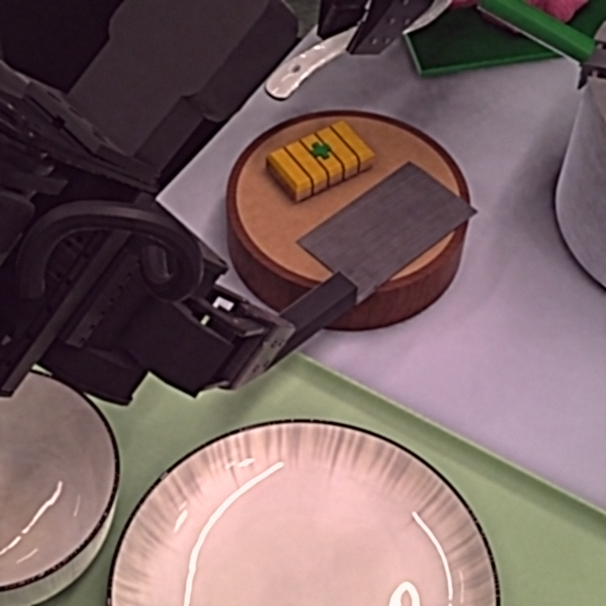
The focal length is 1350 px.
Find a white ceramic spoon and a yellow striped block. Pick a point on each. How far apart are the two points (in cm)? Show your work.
White ceramic spoon: pixel (326, 51), depth ~ 76.6 cm
Yellow striped block: pixel (287, 164), depth ~ 76.2 cm
Gap in the image plane ~ 6.8 cm
Depth gap = 76.6 - 76.2 = 0.4 cm
Distance = sqrt(gap in the image plane**2 + depth gap**2) = sqrt(6.8**2 + 0.4**2) = 6.8 cm
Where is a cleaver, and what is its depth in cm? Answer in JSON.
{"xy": [409, 229], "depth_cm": 75.4}
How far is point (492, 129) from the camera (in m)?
0.86
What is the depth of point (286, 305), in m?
0.75
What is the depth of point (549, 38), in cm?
71.7
